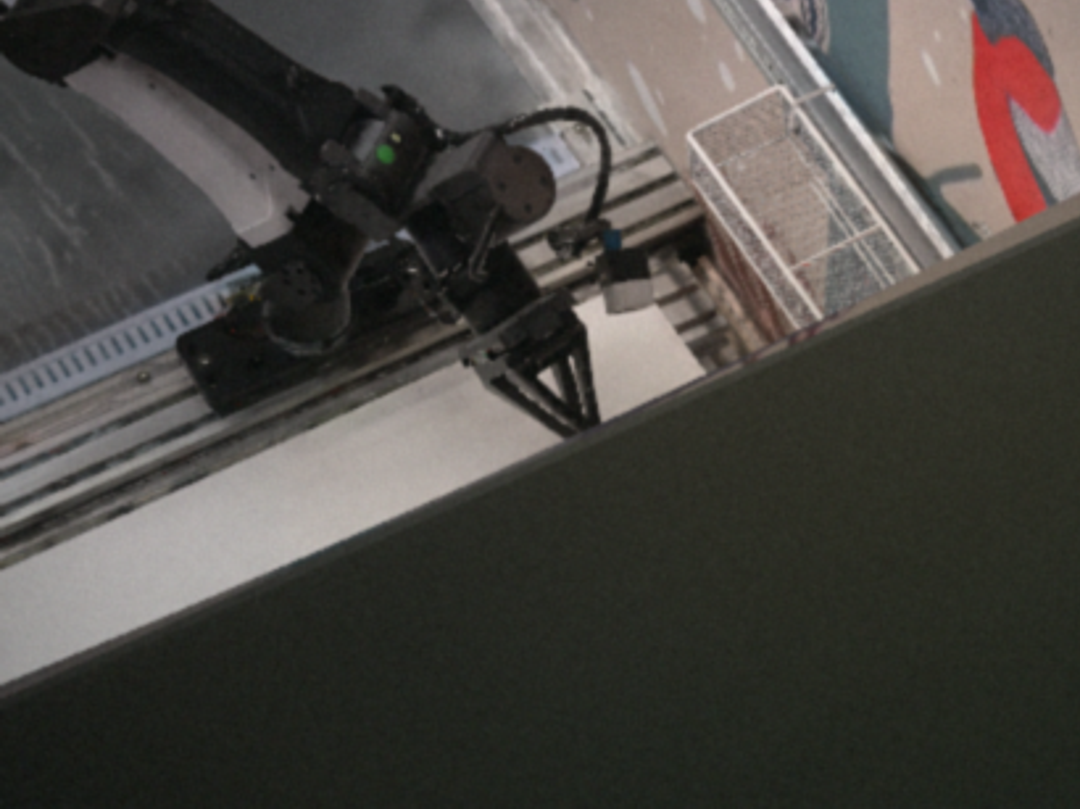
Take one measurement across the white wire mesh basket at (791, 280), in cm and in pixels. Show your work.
Real size ≈ 9.7 cm
Edge pixels: (739, 247), (848, 170)
Size in the image = sqrt((848 - 739)^2 + (247 - 170)^2) = 133 px
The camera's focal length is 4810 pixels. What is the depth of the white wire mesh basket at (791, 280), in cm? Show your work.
Depth = focal length * real size / size in the image = 4810 * 9.7 / 133 = 350.8 cm
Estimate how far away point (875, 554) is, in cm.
266.7
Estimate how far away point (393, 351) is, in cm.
364.5
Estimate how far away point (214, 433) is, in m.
3.598
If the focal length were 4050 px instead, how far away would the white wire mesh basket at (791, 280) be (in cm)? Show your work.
Depth = focal length * real size / size in the image = 4050 * 9.7 / 133 = 295.4 cm
